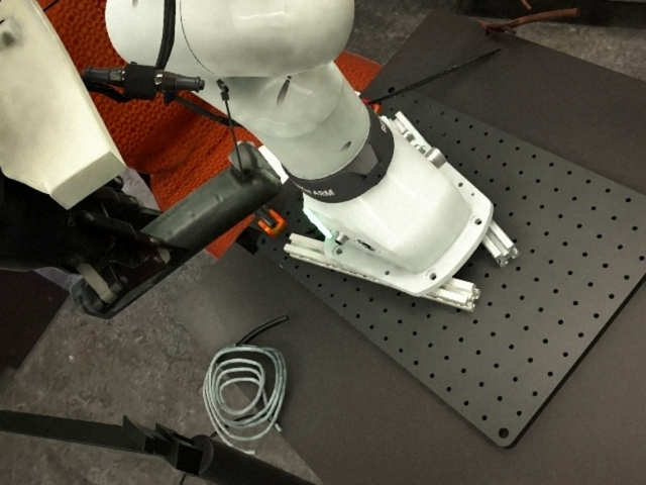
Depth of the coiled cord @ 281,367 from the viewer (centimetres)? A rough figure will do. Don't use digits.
eighty-nine centimetres
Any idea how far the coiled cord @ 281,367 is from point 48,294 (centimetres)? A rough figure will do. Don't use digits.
one hundred sixty-six centimetres
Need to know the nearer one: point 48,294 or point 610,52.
point 610,52
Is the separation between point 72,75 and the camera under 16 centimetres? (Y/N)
N
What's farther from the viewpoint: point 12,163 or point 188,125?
point 188,125
